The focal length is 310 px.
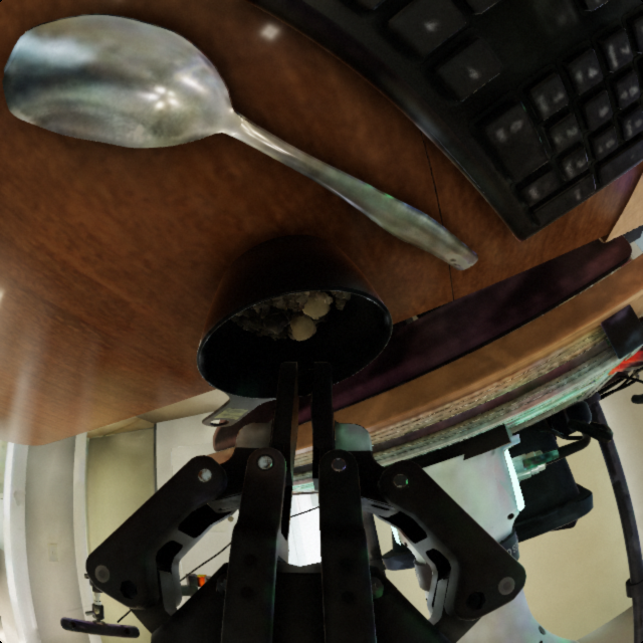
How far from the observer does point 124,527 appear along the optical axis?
0.064 metres

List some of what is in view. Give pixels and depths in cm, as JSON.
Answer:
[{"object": "metal spoon", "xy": [108, 56], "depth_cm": 4.7}]

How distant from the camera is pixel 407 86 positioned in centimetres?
6.9

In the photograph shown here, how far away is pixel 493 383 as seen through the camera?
0.816 ft

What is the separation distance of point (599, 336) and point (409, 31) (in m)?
0.279

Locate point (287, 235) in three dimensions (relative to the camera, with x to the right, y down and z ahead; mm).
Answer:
(-14, -35, 124)

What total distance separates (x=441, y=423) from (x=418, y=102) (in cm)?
26.7

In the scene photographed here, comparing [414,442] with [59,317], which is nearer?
[59,317]

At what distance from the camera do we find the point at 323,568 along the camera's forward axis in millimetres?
60

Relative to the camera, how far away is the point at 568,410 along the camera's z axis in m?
0.354

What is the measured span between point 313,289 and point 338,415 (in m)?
0.248

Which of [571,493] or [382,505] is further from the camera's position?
[571,493]

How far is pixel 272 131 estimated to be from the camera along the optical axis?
8.7cm

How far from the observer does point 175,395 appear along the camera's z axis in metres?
0.241

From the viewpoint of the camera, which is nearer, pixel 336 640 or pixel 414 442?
pixel 336 640

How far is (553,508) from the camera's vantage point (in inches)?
12.08

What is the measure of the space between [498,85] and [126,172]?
0.413ft

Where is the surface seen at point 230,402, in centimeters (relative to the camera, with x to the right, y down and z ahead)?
(-5.1, 4.5, 16.6)
